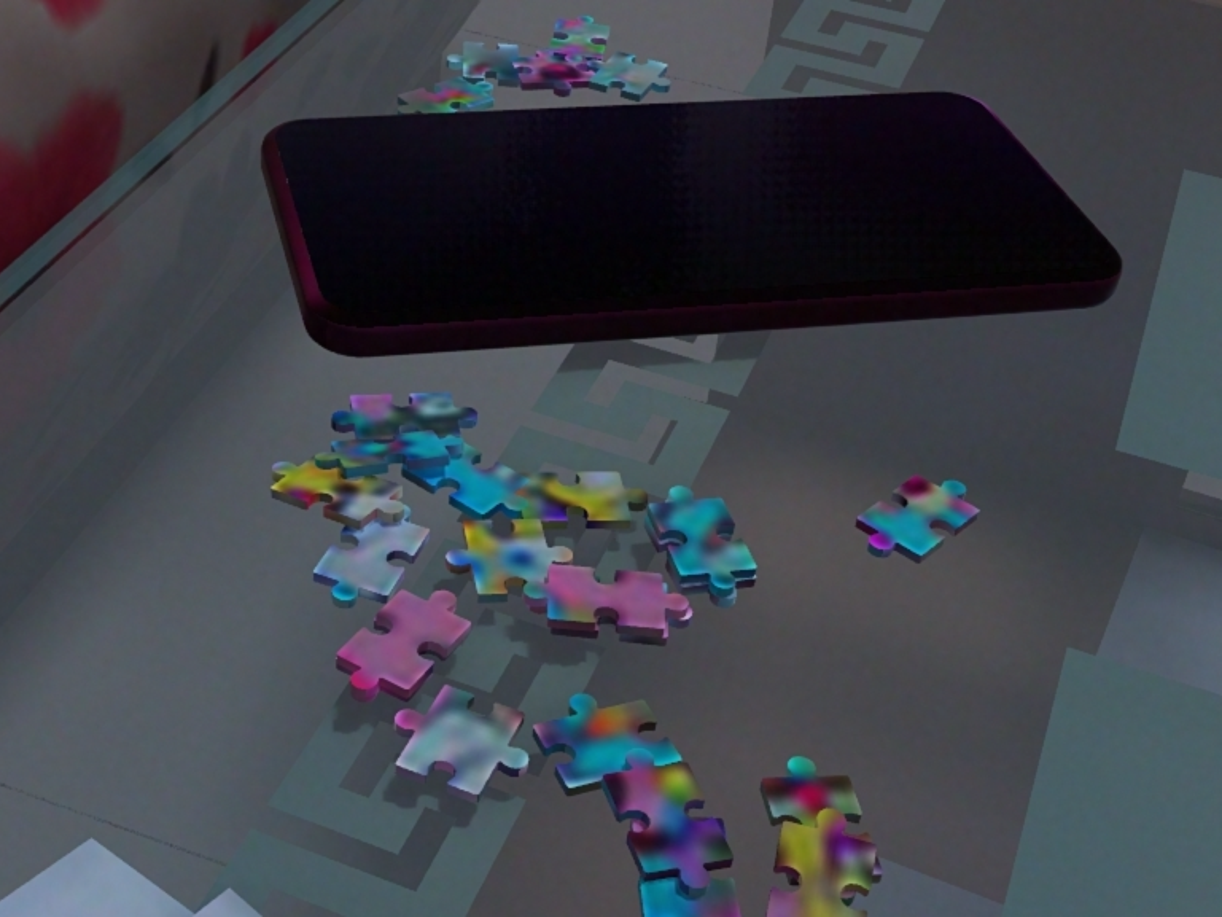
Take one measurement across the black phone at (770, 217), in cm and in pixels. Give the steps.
Physical span ≈ 17.0 cm
Opposite edges: (281, 240), (1075, 204)
Span in the image = sqrt((1075 - 281)^2 + (240 - 204)^2) = 795 px
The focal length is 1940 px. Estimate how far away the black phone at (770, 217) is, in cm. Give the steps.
Depth = focal length * physical span / span in the image = 1940 * 17.0 / 795 = 41.5 cm
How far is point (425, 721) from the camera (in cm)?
29.3
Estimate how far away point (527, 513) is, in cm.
33.4
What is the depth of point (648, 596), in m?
0.32
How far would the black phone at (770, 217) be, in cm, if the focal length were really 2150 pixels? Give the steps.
Depth = focal length * physical span / span in the image = 2150 * 17.0 / 795 = 46.0 cm
